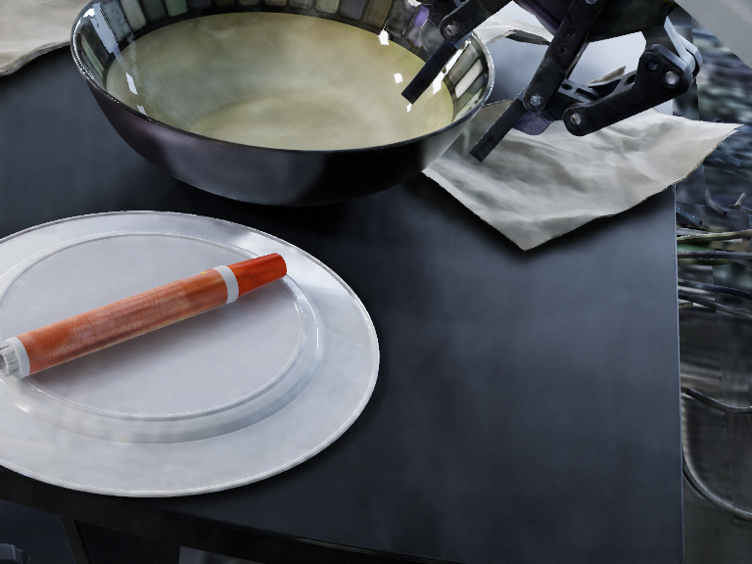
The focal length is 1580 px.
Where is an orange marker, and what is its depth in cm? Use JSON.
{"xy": [48, 350], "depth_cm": 60.4}
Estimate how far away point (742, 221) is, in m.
2.120
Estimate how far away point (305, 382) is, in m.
0.632
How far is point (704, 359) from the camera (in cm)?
190.5
